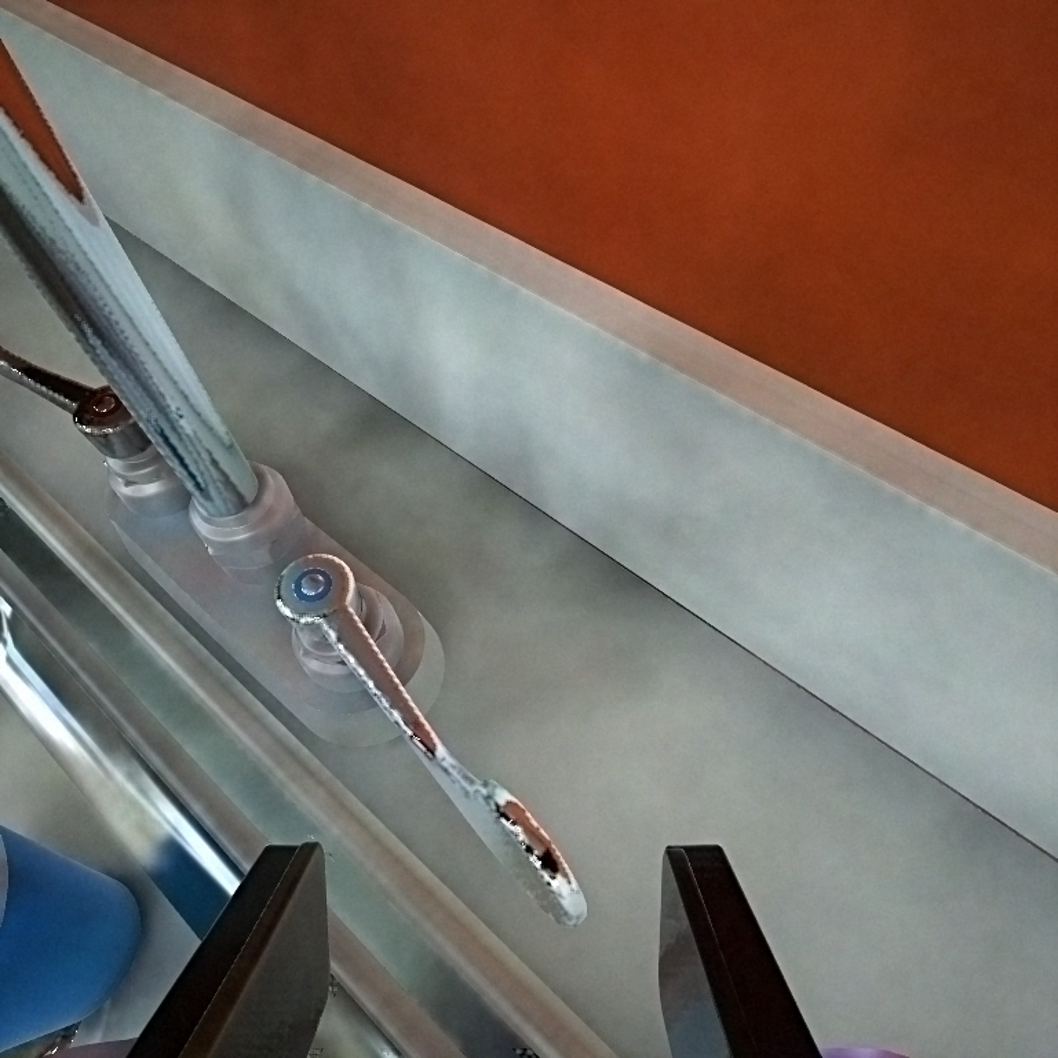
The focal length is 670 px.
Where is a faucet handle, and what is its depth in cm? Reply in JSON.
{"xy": [498, 820], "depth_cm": 11.0}
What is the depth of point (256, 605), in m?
0.222
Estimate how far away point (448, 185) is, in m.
0.204
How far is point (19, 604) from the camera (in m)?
0.244
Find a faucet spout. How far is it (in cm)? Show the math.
Position in the image: (55, 259)
Endpoints: (55, 313), (133, 267)
Size in the image = sqrt((133 - 55)**2 + (313 - 267)**2) = 91 px
Real size ~ 1.8 cm
Distance = focal length * real size / size in the image = 670 * 1.8 / 91 = 13.3 cm
